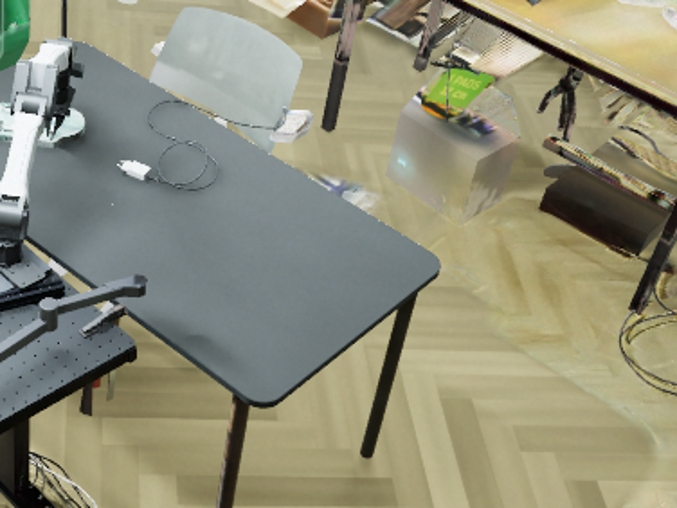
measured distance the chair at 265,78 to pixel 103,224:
0.87 metres
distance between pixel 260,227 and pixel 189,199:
0.20 metres
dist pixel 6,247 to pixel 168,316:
0.38 metres
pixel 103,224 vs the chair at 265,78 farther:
the chair at 265,78
